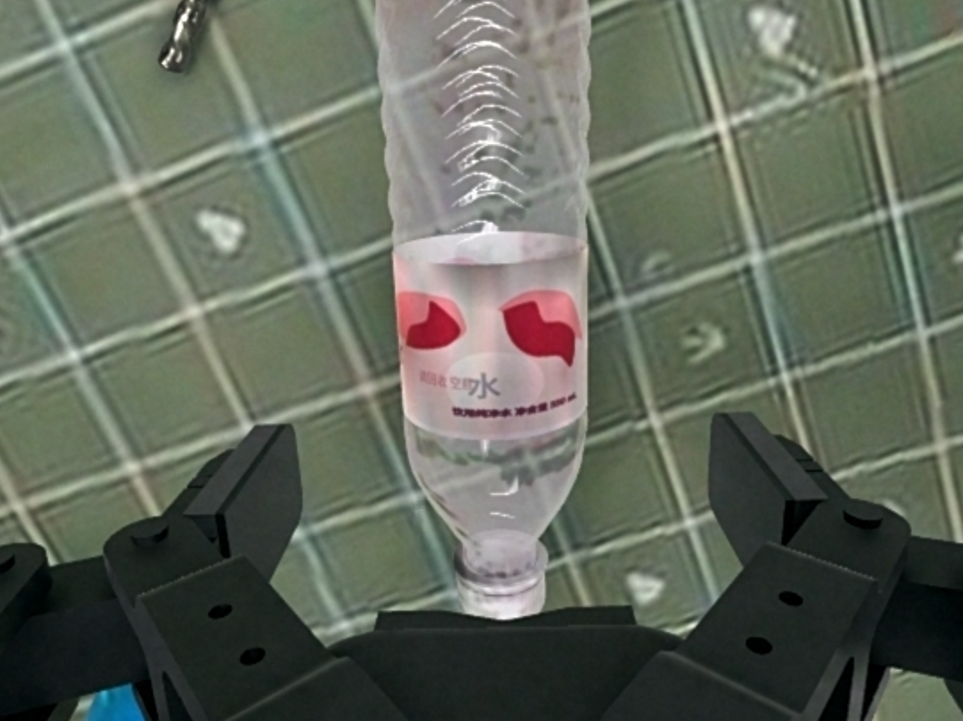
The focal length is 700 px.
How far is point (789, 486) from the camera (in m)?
0.110
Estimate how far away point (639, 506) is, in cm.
27.4
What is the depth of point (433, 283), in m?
0.193
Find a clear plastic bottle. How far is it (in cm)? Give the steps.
Position in the image: (506, 360)
Edge pixels: (393, 220), (585, 220)
Apparent span = 585 - 393 = 192 px
Physical span: about 5.4 cm
Depth = focal length * physical span / apparent span = 700 * 5.4 / 192 = 19.7 cm
